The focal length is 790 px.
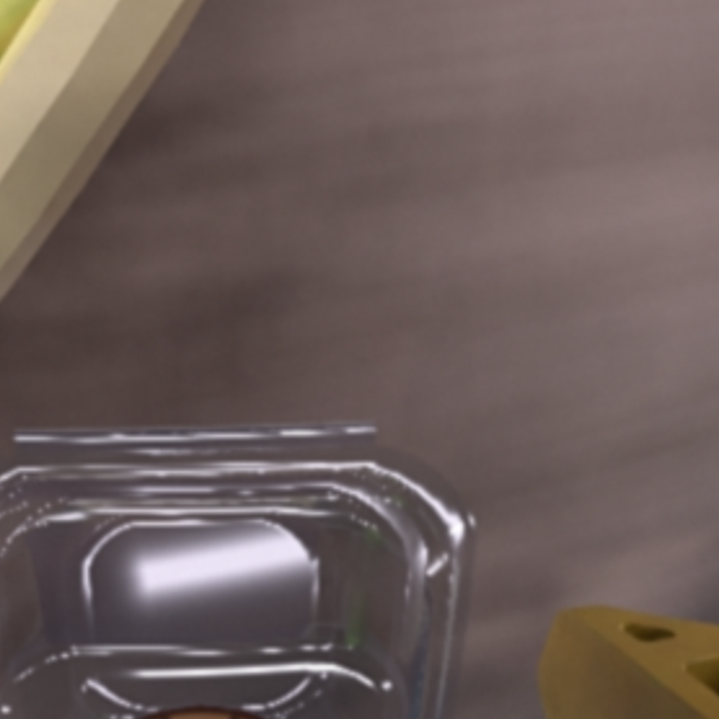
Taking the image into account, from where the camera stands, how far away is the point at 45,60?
42 mm

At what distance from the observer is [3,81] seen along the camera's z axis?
42mm

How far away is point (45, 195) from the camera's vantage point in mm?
45

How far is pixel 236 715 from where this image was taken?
0.09 metres

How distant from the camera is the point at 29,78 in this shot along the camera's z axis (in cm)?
4.2
